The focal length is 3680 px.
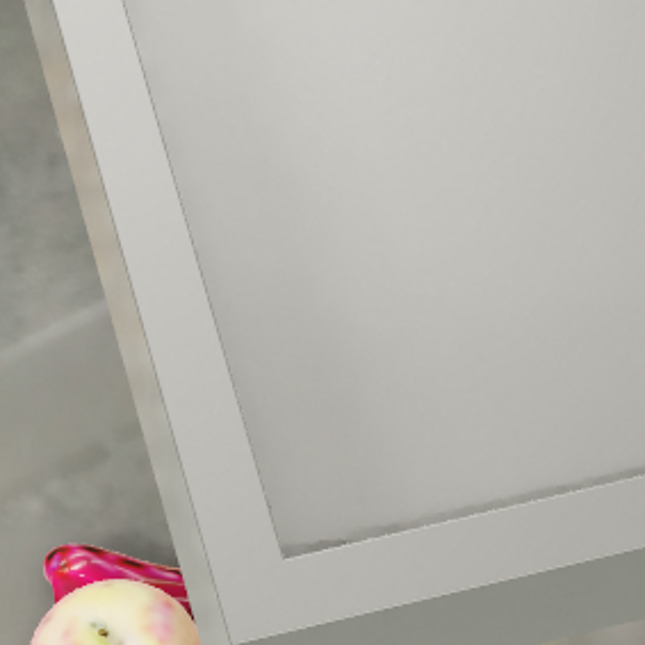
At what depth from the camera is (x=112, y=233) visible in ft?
4.08

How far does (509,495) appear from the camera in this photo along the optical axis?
1.27 m

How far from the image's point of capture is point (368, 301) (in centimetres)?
130.0

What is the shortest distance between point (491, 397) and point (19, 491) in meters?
0.59

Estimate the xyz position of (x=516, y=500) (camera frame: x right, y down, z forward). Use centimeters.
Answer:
(6.7, 6.1, 127.3)

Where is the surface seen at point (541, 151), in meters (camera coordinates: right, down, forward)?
(0.079, -0.062, 1.329)

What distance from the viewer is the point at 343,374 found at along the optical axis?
128.8cm

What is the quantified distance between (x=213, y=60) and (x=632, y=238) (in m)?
0.17

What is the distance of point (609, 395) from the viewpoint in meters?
1.29

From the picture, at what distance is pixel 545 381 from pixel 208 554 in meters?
0.16

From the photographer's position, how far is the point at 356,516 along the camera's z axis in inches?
49.86

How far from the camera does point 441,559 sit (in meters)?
1.19

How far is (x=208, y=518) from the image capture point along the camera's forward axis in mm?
1195

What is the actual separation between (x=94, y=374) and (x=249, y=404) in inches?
23.36

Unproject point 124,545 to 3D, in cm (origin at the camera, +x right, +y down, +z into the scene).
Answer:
(-9.9, 11.1, 183.0)

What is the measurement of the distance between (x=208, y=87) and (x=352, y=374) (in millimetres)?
123

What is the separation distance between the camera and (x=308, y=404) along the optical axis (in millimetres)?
1282

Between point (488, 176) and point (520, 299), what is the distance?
4.9cm
